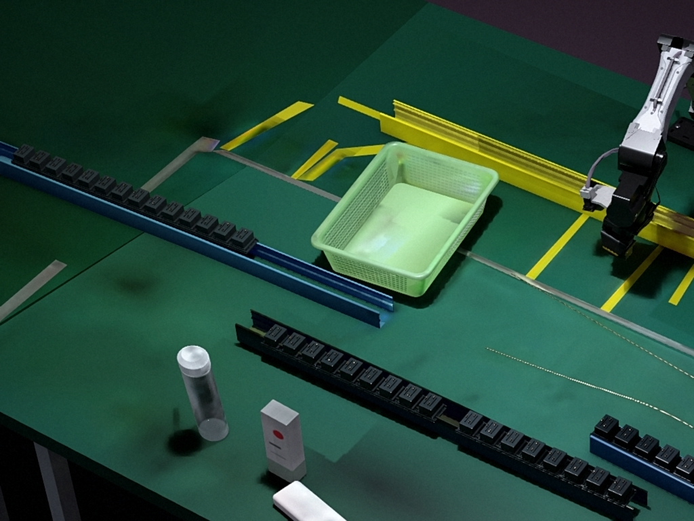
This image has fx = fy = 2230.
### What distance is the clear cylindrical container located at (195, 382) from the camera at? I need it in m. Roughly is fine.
Approximately 4.0 m

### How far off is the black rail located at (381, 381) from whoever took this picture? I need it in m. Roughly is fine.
Approximately 4.1 m

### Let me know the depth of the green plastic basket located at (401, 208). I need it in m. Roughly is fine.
Approximately 4.6 m

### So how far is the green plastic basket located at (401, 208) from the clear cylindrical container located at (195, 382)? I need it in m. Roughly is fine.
Approximately 0.7 m

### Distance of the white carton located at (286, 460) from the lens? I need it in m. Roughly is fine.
Approximately 4.0 m

